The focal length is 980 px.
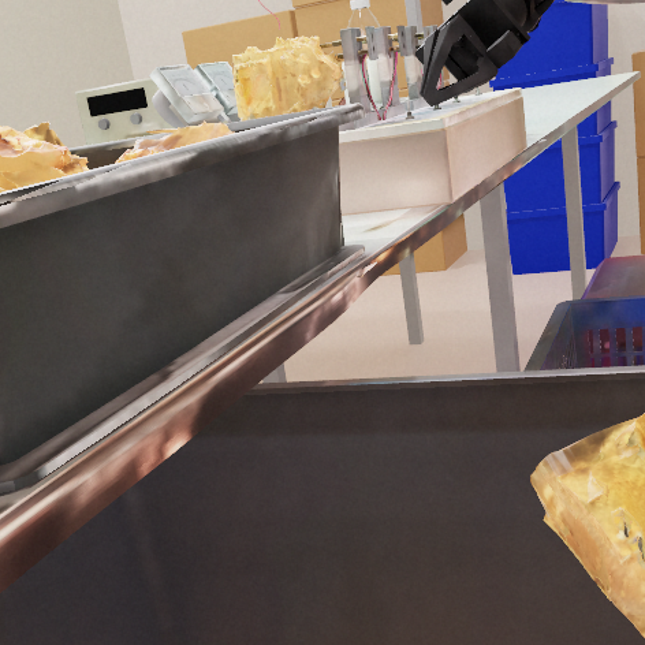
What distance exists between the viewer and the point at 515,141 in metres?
1.133

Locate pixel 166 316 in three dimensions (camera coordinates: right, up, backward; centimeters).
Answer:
(-6.9, 0.2, -43.7)

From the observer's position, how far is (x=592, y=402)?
51.5cm

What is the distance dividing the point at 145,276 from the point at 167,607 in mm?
301

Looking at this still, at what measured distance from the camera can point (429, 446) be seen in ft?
1.806

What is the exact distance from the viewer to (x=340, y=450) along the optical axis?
0.570 meters

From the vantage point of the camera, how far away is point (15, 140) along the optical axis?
0.659 meters

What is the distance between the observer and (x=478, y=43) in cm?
98.4

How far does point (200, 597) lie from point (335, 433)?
15.5cm

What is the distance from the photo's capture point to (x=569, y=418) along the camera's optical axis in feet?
1.708

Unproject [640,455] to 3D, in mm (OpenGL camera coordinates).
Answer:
(94, -40, -288)

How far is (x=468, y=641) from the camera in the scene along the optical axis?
1.849ft

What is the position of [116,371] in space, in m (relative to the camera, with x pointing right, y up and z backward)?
(-0.084, -0.020, -0.399)

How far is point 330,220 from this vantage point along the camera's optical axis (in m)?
0.643
